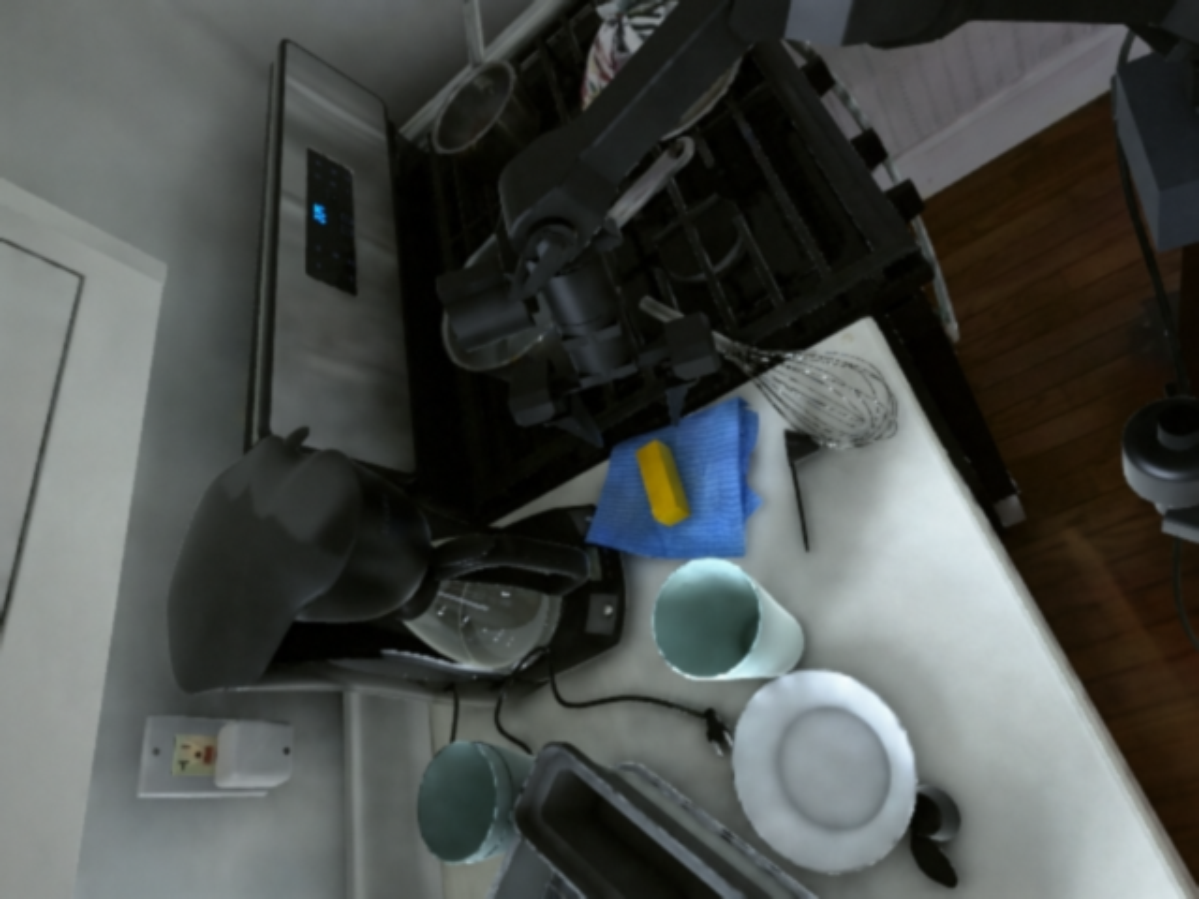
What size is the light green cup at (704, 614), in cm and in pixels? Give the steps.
True size ≈ 11.6 cm
Opposite edges: (668, 578), (767, 677)
Apparent size = √((767 − 668)² + (677 − 578)²) = 140 px
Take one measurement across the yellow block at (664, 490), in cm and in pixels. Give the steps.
True size ≈ 8.5 cm
Opposite edges: (650, 443), (674, 522)
Apparent size = √((674 − 650)² + (522 − 443)²) = 83 px
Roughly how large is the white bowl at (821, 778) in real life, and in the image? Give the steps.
True size ≈ 13.7 cm
Opposite edges: (759, 835), (888, 706)
Apparent size = √((888 − 759)² + (835 − 706)²) = 182 px
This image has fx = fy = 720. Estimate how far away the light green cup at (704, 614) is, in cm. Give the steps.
Distance from the camera = focal length × true size ÷ apparent size = 720 × 11.6 ÷ 140 = 59.7 cm
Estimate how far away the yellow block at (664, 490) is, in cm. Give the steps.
Distance from the camera = focal length × true size ÷ apparent size = 720 × 8.5 ÷ 83 = 73.7 cm
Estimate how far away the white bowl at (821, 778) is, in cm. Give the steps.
Distance from the camera = focal length × true size ÷ apparent size = 720 × 13.7 ÷ 182 = 54.2 cm
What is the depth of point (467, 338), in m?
0.564
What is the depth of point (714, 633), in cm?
60.3
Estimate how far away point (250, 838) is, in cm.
63.5
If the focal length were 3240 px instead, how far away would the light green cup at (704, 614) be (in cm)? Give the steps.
Distance from the camera = focal length × true size ÷ apparent size = 3240 × 11.6 ÷ 140 = 268.5 cm
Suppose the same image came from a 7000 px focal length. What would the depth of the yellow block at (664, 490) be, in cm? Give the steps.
Distance from the camera = focal length × true size ÷ apparent size = 7000 × 8.5 ÷ 83 = 716.9 cm
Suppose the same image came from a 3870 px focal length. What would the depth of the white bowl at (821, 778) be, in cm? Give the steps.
Distance from the camera = focal length × true size ÷ apparent size = 3870 × 13.7 ÷ 182 = 291.3 cm
